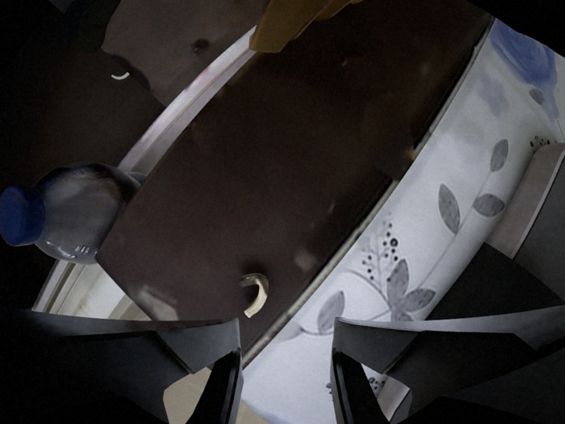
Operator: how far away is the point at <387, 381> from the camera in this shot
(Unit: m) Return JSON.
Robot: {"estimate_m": 0.142}
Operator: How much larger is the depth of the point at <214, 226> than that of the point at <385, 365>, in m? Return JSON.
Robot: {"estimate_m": 0.112}
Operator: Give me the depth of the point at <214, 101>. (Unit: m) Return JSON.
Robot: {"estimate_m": 0.153}
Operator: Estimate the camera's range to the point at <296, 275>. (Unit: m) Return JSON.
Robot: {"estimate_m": 0.153}
